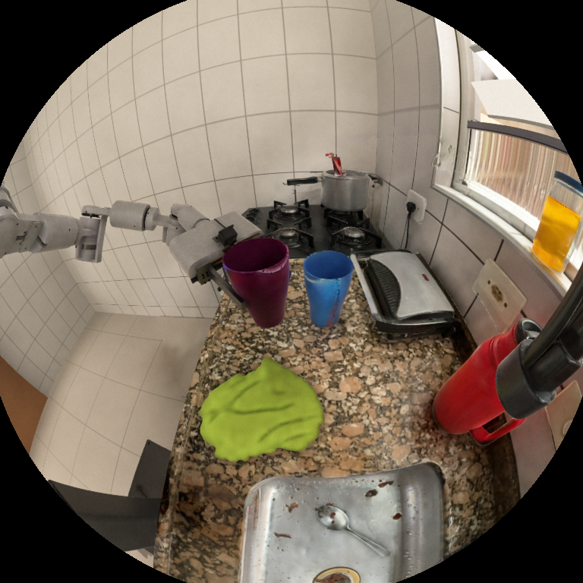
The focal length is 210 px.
Please tell me the depth of the black stove near <332, 244> as seen from the camera. I need it in m. No need to be exact. Digits only.
0.65
In the actual world, the purple cup near <258, 253> is how far from the black sink faucet near <515, 369>, in m? No need to be exact. Digits only.
0.34
In this image, is the silver sandwich press near <424, 308> over 0.7 metres away from the camera? (yes/no)
no
More than 0.7 metres between the camera and the purple cup near <258, 253>? (yes/no)
no
I want to know how far the black stove near <332, 244> is from the pressure cooker near <338, 189>. I need it in m. No need to be exact. Digits only.
0.25
